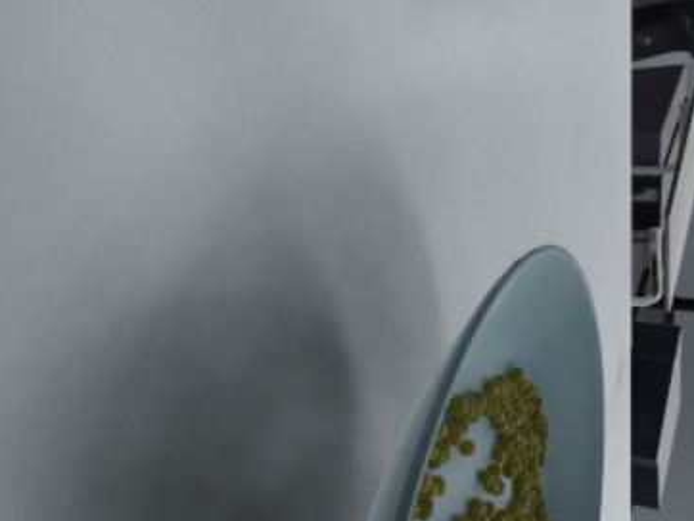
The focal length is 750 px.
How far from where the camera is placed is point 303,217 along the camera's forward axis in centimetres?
18.5

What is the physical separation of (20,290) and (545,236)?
31.1 cm

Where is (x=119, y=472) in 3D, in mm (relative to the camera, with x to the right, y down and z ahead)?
(-42, 39, 133)

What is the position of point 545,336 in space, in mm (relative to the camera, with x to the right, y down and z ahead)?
(55, 22, 216)

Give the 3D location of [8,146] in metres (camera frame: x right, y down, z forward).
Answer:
(-0.050, -0.017, 0.110)

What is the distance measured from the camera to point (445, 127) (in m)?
0.260

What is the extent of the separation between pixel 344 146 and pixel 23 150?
0.328 ft

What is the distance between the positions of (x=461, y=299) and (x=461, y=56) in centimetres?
8.5

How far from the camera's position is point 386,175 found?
0.731 feet

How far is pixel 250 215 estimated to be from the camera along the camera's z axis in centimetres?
16.5

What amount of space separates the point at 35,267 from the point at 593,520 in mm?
215

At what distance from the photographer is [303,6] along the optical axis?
0.587 feet

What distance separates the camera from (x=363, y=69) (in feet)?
0.677

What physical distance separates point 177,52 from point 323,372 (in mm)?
91

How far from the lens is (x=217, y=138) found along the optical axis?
6.05 inches

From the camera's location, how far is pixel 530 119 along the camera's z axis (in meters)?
0.344

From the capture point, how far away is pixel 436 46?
0.247m

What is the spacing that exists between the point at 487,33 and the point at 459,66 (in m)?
0.030
